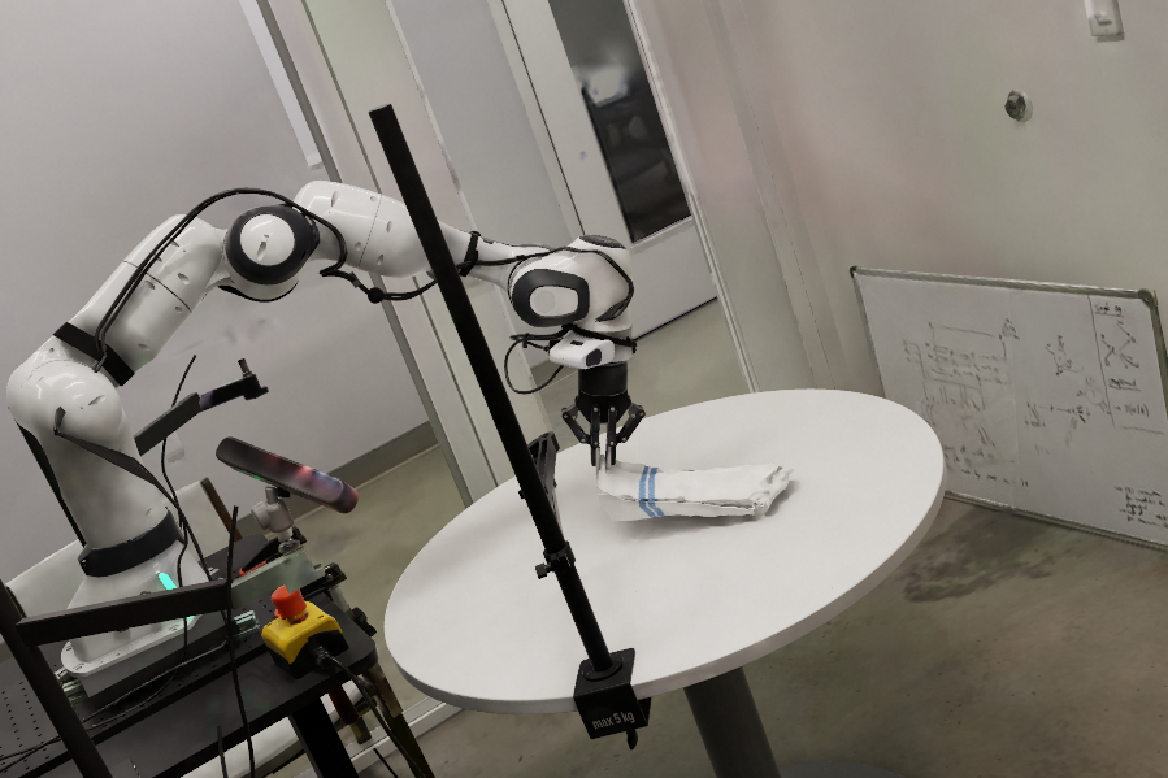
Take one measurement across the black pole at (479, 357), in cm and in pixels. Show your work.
Physical size ≈ 57.8 cm
Endpoints: (379, 106), (557, 552)
Apparent size = √((557 − 379)² + (552 − 106)²) = 480 px
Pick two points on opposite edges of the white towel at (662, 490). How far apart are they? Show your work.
Physical size ≈ 27.0 cm
Endpoints: (597, 487), (776, 496)
Apparent size = √((776 − 597)² + (496 − 487)²) = 179 px
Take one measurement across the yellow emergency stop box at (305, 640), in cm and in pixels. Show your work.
Physical size ≈ 7.7 cm
Endpoints: (292, 618), (321, 668)
Apparent size = √((321 − 292)² + (668 − 618)²) = 58 px
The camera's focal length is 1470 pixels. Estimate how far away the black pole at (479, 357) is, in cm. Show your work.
Distance from the camera = focal length × physical size / apparent size = 1470 × 57.8 / 480 = 177.0 cm
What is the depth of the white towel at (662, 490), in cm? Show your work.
Distance from the camera = focal length × physical size / apparent size = 1470 × 27.0 / 179 = 221.7 cm
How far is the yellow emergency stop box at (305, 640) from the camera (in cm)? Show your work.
Distance from the camera = focal length × physical size / apparent size = 1470 × 7.7 / 58 = 195.2 cm
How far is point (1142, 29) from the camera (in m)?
2.559
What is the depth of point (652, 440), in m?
2.587
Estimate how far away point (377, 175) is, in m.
3.086
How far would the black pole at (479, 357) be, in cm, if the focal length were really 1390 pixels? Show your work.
Distance from the camera = focal length × physical size / apparent size = 1390 × 57.8 / 480 = 167.4 cm
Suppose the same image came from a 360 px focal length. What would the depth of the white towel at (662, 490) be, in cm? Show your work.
Distance from the camera = focal length × physical size / apparent size = 360 × 27.0 / 179 = 54.3 cm
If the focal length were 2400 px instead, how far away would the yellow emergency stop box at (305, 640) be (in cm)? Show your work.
Distance from the camera = focal length × physical size / apparent size = 2400 × 7.7 / 58 = 318.6 cm
